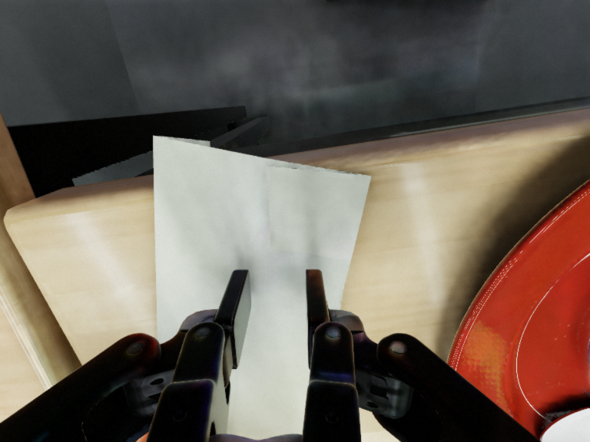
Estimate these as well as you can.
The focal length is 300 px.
the surface at 89,404 depth value ... 7.4 cm.
the surface at 64,117 z distance from camera ... 105.2 cm.
camera range to the surface at 67,8 ... 93.5 cm.
measured depth of the surface at 300,156 ... 15.6 cm.
the surface at 295,190 depth (from camera) ... 13.0 cm.
the surface at 3,99/the surface at 109,143 closer to camera ... The surface at 109,143.
the surface at 109,143 to the surface at 89,404 straight line ... 24.9 cm.
